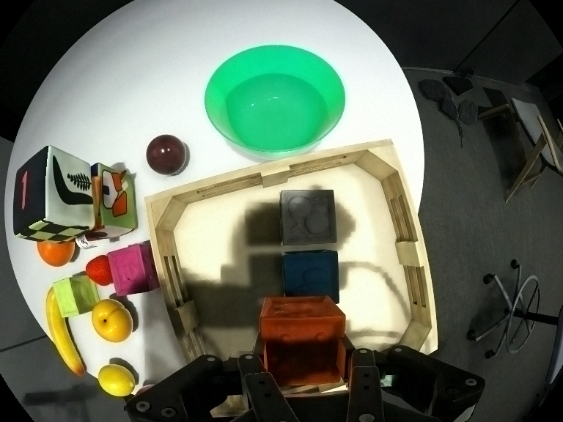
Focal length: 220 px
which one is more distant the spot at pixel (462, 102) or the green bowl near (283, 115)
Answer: The spot at pixel (462, 102)
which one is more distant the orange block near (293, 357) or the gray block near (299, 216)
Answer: The gray block
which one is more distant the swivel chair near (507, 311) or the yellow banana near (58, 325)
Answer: The swivel chair
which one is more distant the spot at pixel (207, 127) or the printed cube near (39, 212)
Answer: The spot at pixel (207, 127)
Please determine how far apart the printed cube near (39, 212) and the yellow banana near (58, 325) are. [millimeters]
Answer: Approx. 277 mm
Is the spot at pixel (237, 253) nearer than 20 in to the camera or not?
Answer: Yep
